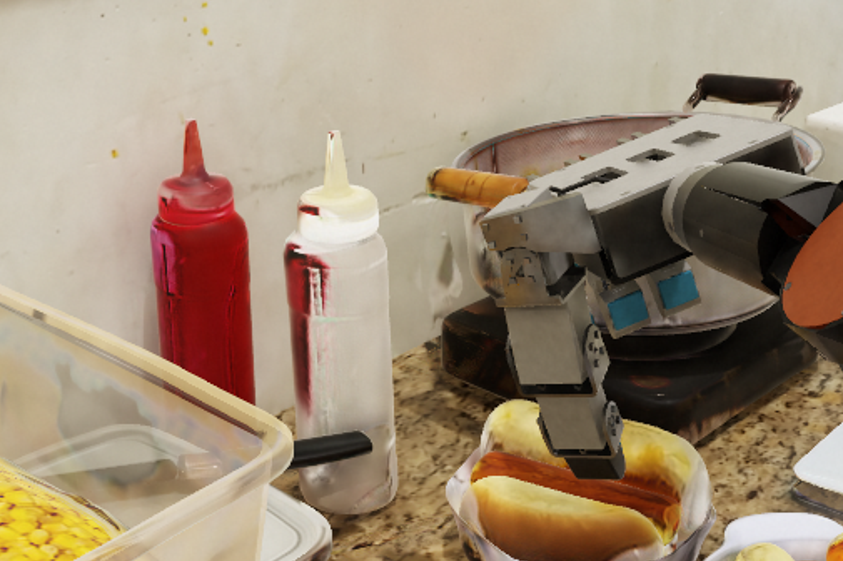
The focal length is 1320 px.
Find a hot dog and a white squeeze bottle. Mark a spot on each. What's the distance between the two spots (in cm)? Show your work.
Hot dog: at (576, 546), depth ≈ 72.4 cm
White squeeze bottle: at (354, 394), depth ≈ 80.5 cm
Offset across the image ≈ 14.5 cm
Depth offset = 80.5 - 72.4 = 8.1 cm
Straight-line distance = √(offset across the image² + depth offset²) = √(14.5² + 8.1²) = 16.6 cm
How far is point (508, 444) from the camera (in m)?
0.807
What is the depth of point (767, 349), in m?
0.952
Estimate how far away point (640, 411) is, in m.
0.884
